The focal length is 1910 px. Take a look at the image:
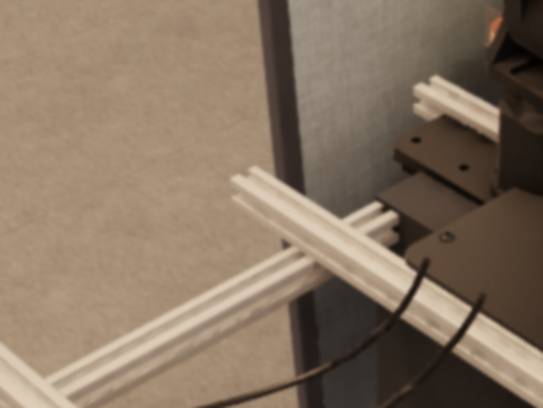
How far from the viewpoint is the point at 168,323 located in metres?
1.02

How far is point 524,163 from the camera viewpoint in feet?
3.44

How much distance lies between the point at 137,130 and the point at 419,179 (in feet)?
3.84

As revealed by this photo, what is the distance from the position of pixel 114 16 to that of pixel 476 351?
156.9 cm

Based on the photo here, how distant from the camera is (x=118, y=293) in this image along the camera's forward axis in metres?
2.00

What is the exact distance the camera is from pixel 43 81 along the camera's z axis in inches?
92.65

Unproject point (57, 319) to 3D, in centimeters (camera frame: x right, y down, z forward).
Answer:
(-22.0, 11.9, 196.3)

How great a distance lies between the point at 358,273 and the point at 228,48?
54.80 inches

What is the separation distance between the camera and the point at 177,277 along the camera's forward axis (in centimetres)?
201.5

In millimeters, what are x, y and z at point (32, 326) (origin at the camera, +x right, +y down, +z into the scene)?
(-244, 126, 1955)

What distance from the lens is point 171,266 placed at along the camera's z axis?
2031 millimetres

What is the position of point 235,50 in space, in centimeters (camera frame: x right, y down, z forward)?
(-4.5, -19.2, 239.4)

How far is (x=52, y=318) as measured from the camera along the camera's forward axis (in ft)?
6.45

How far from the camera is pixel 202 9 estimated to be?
2.48 m

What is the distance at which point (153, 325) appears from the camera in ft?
3.33

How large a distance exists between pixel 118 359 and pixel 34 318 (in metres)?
0.99

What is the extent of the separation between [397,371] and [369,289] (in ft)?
0.49

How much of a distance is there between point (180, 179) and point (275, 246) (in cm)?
17.2
